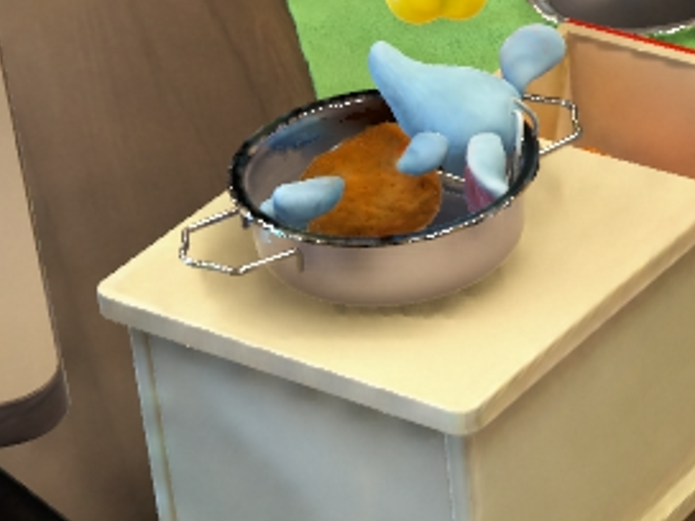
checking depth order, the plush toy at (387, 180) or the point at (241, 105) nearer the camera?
plush toy at (387, 180)
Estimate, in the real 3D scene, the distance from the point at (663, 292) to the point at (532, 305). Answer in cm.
6.2
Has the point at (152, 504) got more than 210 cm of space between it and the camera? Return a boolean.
false
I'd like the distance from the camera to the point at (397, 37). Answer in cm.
142.2
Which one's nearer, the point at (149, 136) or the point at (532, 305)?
point at (532, 305)
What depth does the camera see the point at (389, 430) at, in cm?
101.3
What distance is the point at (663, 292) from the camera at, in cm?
106.7
